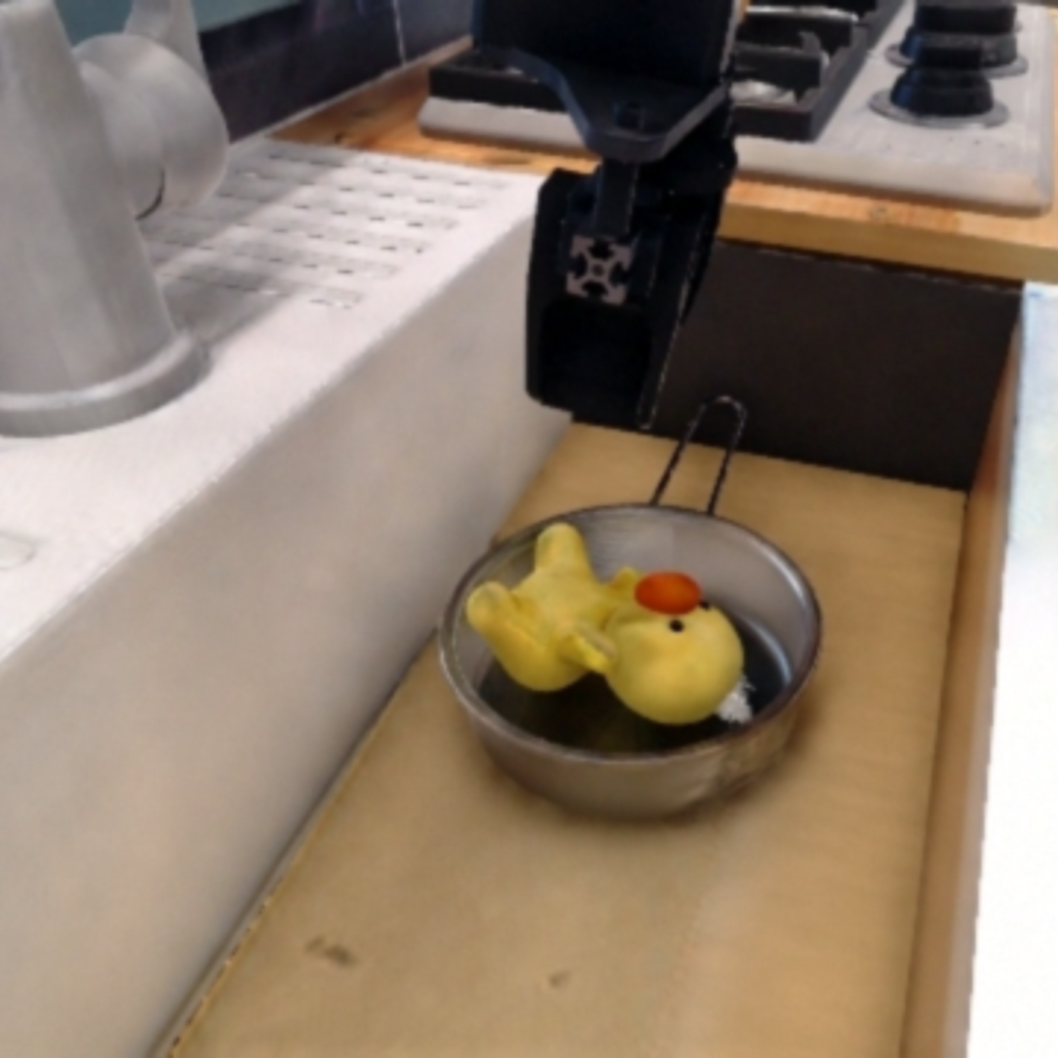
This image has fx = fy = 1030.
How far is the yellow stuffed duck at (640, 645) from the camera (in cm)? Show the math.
True size ≈ 7.4 cm
Endpoints: (491, 582), (748, 691)
Size in pixels = √((748 - 491)² + (691 - 582)²) = 279 px
Distance from the camera = focal length × true size / size in pixels = 1030 × 7.4 / 279 = 27.3 cm
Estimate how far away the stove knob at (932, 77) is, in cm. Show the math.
True size ≈ 3.1 cm
Endpoints: (899, 75), (990, 81)
Size in pixels = √((990 - 899)² + (81 - 75)²) = 91 px
Distance from the camera = focal length × true size / size in pixels = 1030 × 3.1 / 91 = 35.1 cm
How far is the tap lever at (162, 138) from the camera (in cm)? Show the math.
True size ≈ 4.1 cm
Endpoints: (129, 18), (183, 211)
Size in pixels = √((183 - 129)² + (211 - 18)²) = 200 px
Distance from the camera = focal length × true size / size in pixels = 1030 × 4.1 / 200 = 21.1 cm
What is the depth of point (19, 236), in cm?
18.7
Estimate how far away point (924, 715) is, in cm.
27.6
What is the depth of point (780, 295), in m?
0.33
